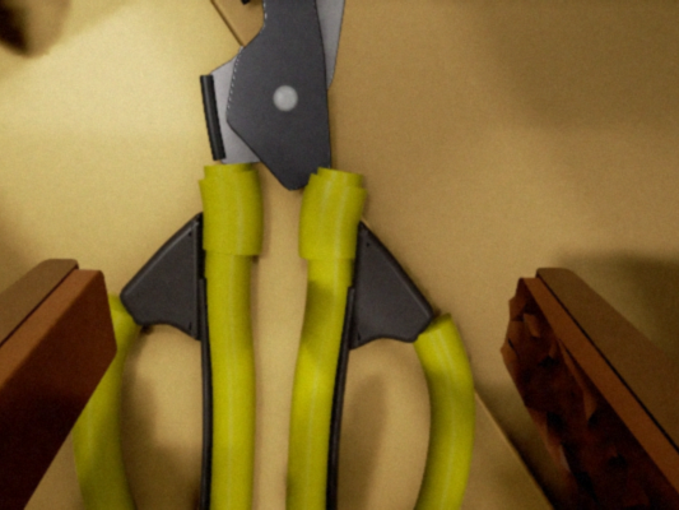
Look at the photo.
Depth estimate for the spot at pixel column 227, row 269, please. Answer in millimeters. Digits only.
114

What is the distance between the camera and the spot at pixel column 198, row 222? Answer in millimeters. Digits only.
113

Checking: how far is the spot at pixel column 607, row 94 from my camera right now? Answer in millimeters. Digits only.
116

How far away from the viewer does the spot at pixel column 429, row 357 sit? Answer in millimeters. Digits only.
119

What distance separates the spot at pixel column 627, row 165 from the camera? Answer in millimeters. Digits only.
119

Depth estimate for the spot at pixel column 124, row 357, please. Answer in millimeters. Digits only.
122

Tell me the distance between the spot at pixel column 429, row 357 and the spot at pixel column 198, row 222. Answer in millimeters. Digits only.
60

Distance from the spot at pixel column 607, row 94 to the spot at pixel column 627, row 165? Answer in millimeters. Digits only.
16

